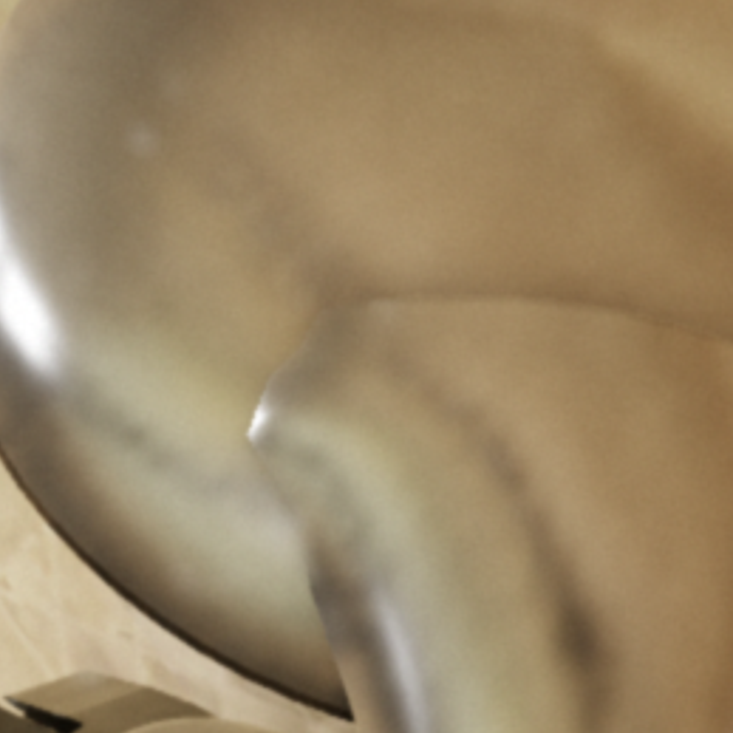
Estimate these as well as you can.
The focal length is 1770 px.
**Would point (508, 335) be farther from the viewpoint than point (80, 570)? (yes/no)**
no

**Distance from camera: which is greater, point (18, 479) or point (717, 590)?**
point (18, 479)

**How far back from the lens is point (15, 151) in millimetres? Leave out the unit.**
143

